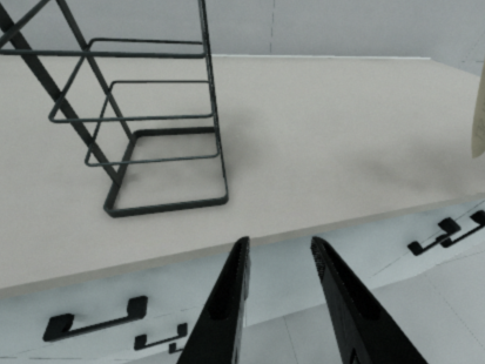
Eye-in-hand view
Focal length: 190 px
### In end-effector terms, how much left/right and up/down until the tool tip points at the point at (110, 174)? Answer in a sentence.
Move 0.156 metres to the left and 0.017 metres up to align with the point at (110, 174).

### left/right distance from the fingertips to the point at (46, 338)
Tell me briefly.
Roughly 0.252 metres to the left for the point at (46, 338).

### How far left/right must the TCP travel to sit in line with the point at (142, 196)? Tell me briefly.
That's 0.132 metres to the left.

### The point at (46, 338) - up or down from the tool axis in the wrist image? Tell me briefly.
Nudge it down.

### How deep is the point at (110, 174) relative to the fingertips, in the gripper's pointing direction? Tell me briefly.
0.081 metres from the fingertips.

### Along the approach axis only, how far from the fingertips to the point at (46, 338)? Tell me briefly.
Roughly 0.023 metres ahead of the tips.

